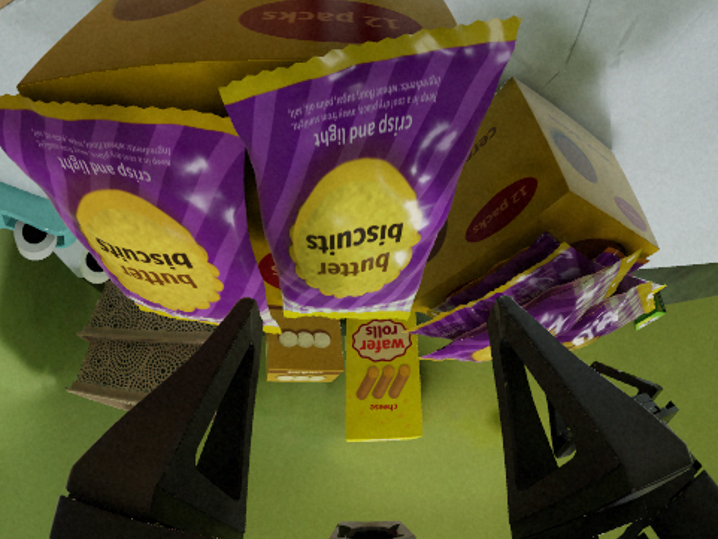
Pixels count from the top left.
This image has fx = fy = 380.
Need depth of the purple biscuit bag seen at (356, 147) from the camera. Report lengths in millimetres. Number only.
100
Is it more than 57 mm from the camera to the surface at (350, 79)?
Yep
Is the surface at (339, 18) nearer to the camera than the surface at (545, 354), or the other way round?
surface at (545, 354)
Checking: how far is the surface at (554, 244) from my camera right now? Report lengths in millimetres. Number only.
239
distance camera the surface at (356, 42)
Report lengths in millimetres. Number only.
98
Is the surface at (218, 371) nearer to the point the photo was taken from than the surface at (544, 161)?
Yep
